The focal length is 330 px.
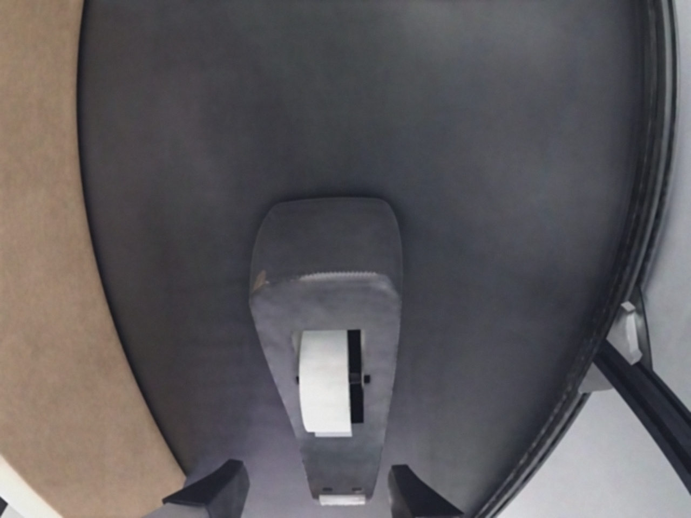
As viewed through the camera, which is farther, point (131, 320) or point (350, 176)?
point (131, 320)

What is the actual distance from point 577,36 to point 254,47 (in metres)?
0.171

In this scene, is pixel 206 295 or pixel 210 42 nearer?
pixel 210 42

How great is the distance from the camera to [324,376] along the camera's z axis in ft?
0.397

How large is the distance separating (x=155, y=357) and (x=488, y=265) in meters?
0.223

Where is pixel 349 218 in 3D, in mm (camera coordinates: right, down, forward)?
(1, -16, 127)

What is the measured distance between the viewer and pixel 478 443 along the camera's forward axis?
0.229 m

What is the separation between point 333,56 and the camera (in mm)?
128

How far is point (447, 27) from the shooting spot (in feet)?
0.397

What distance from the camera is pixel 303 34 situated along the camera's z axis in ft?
0.407

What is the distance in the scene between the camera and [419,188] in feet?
0.498

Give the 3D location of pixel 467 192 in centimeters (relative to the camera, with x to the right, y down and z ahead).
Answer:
(6.1, -3.3, 15.2)

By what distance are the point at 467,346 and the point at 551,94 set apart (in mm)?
155

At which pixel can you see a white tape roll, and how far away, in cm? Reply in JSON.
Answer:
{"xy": [319, 400], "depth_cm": 11.9}

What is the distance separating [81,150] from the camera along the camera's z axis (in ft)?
0.460

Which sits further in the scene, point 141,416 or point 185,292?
point 141,416

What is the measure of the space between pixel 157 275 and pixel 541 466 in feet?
1.154

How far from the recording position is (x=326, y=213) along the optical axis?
131 mm
